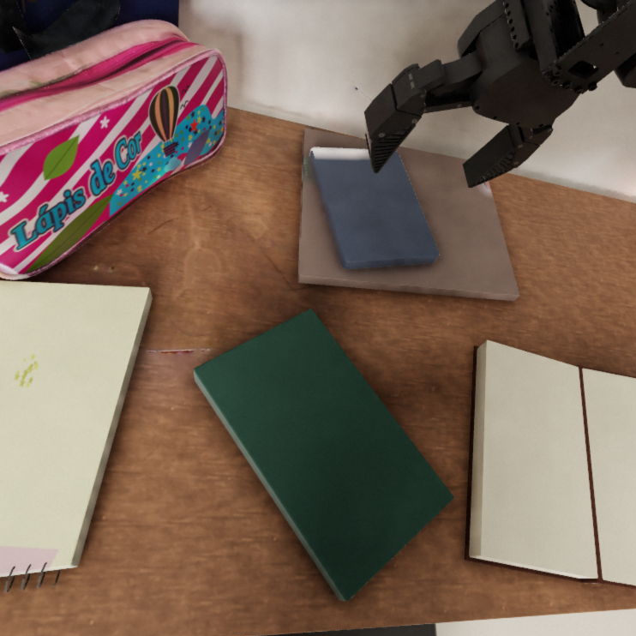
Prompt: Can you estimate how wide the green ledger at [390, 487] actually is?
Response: approximately 11.0 cm

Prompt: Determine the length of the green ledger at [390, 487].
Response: approximately 19.4 cm

